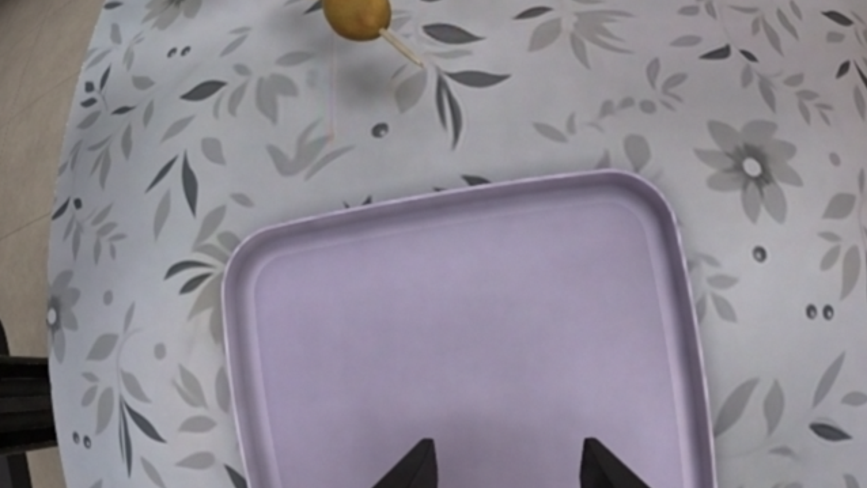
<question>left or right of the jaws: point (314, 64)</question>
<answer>Left, no doubt.</answer>
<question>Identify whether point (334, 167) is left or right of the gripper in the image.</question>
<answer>Left, no doubt.</answer>
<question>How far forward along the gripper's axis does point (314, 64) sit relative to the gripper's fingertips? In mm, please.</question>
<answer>Approximately 168mm.</answer>
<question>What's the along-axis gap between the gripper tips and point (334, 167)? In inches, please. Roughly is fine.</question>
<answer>Roughly 5in.</answer>
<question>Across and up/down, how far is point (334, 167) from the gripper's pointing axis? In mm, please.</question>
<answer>The gripper should go 87mm left and 57mm up.</answer>
